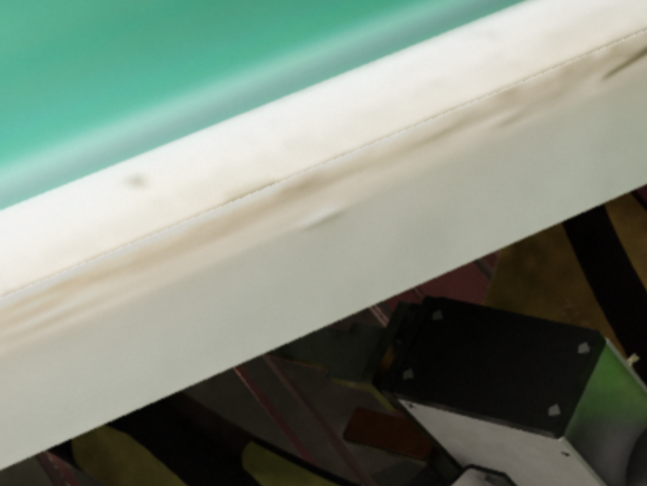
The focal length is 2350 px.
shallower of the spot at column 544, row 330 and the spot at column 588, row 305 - The spot at column 544, row 330
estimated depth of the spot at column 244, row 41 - 0.812 metres
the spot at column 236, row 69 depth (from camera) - 0.802 metres
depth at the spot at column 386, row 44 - 0.812 metres
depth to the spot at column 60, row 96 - 0.792 metres
